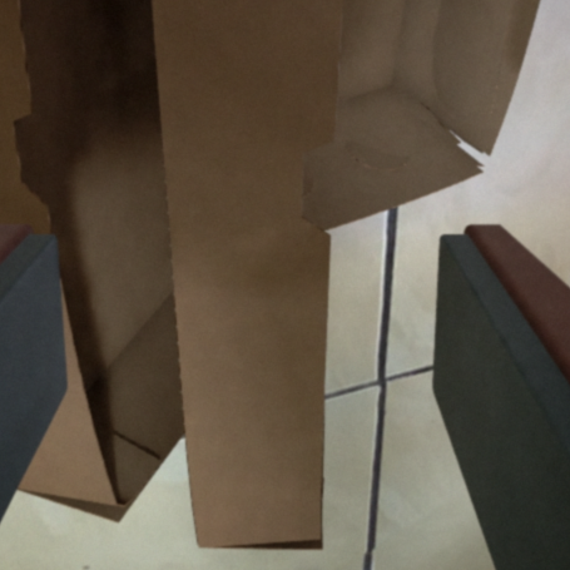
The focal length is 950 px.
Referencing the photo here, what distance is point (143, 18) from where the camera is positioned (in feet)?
0.669

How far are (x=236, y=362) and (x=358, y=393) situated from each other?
0.333 metres

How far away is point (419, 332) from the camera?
18.50 inches

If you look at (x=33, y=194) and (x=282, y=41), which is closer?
(x=282, y=41)

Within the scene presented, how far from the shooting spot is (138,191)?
0.222m

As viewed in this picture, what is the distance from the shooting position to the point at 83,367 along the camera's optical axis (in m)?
0.221

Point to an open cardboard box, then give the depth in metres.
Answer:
(267,62), 0.122 metres

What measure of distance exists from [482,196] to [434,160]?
12.1 cm

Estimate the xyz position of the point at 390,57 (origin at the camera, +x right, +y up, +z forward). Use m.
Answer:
(0.036, 0.078, 0.321)

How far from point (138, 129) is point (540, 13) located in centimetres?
21.9

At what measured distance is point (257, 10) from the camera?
4.63 inches

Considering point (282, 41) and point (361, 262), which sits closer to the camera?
point (282, 41)

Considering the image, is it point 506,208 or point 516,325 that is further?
point 506,208

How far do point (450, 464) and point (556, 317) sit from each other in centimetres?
49.0

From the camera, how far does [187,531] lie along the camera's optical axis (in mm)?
510

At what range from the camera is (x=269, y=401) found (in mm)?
163

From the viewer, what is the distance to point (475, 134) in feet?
1.026

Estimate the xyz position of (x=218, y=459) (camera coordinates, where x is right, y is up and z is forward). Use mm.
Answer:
(-12, -32, 174)
